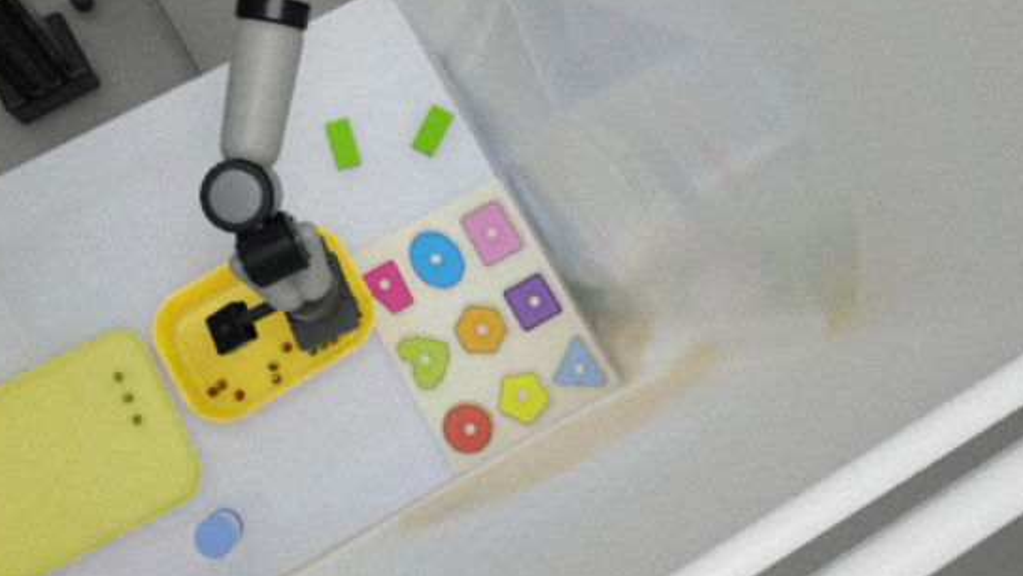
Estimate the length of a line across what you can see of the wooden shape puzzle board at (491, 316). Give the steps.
Real span ~ 21.5 cm
Edge pixels: (398, 368), (558, 279)
Span in pixels = sqrt((558 - 398)**2 + (368 - 279)**2) = 183 px
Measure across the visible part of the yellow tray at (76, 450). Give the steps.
Real span ~ 21.3 cm
Edge pixels: (6, 381), (89, 553)
Span in pixels = sqrt((89 - 6)**2 + (553 - 381)**2) = 191 px
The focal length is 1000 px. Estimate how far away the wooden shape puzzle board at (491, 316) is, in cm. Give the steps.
Depth = focal length * real span / span in pixels = 1000 * 21.5 / 183 = 117.5 cm
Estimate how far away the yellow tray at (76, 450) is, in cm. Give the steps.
Depth = focal length * real span / span in pixels = 1000 * 21.3 / 191 = 111.5 cm
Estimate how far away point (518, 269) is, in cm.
117.8
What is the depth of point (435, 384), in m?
1.15
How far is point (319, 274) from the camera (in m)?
0.91
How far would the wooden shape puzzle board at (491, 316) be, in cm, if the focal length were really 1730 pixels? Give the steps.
Depth = focal length * real span / span in pixels = 1730 * 21.5 / 183 = 203.3 cm
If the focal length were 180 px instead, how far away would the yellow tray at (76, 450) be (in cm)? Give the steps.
Depth = focal length * real span / span in pixels = 180 * 21.3 / 191 = 20.1 cm
